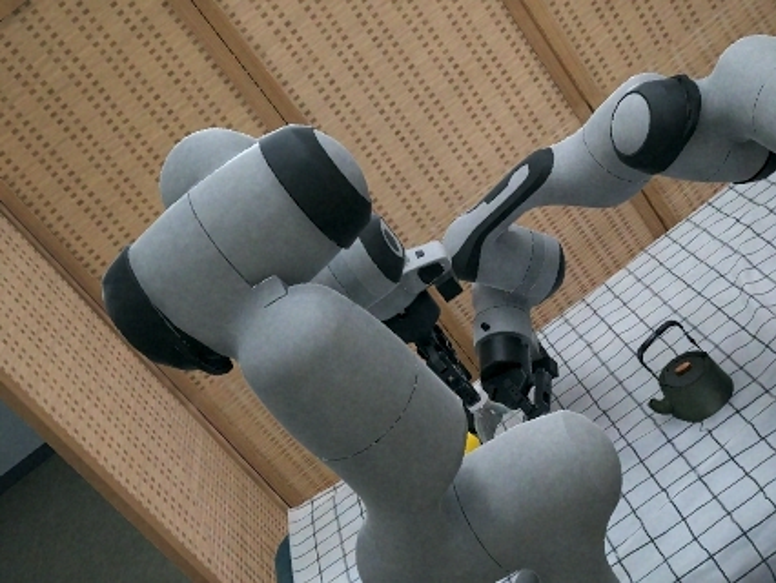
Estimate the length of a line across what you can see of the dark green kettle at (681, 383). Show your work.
Actual size ~ 13.7 cm
Opposite edges: (643, 343), (712, 415)
Size in the image = sqrt((712 - 643)**2 + (415 - 343)**2) = 100 px
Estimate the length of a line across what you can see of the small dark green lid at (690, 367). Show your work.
Actual size ~ 5.9 cm
Opposite edges: (667, 383), (703, 359)
Size in the image = sqrt((703 - 667)**2 + (383 - 359)**2) = 43 px
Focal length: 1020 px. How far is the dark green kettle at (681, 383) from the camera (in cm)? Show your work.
Depth = focal length * actual size / size in the image = 1020 * 13.7 / 100 = 139.7 cm
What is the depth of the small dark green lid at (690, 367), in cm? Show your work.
Depth = focal length * actual size / size in the image = 1020 * 5.9 / 43 = 140.0 cm
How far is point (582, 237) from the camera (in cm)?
210.5
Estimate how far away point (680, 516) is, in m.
1.267
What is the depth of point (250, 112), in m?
1.874
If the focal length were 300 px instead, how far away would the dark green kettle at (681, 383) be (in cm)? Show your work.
Depth = focal length * actual size / size in the image = 300 * 13.7 / 100 = 41.1 cm
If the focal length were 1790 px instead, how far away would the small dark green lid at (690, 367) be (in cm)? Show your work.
Depth = focal length * actual size / size in the image = 1790 * 5.9 / 43 = 245.6 cm
